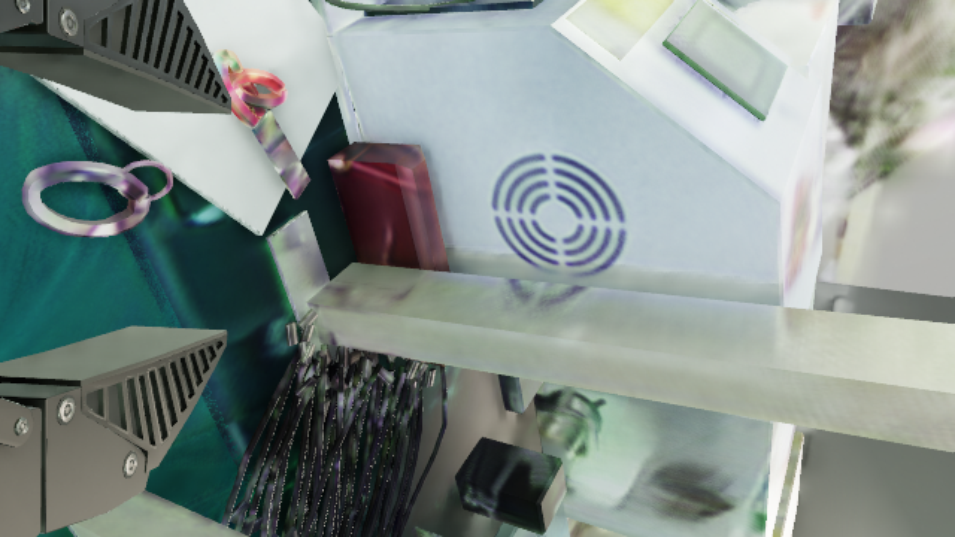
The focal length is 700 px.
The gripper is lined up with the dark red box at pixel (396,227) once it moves 1.4 cm right and 0.1 cm down.
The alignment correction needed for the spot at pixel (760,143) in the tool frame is 23.3 cm right and 4.7 cm up.
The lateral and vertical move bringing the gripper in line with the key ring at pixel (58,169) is 11.3 cm left and 2.5 cm up.
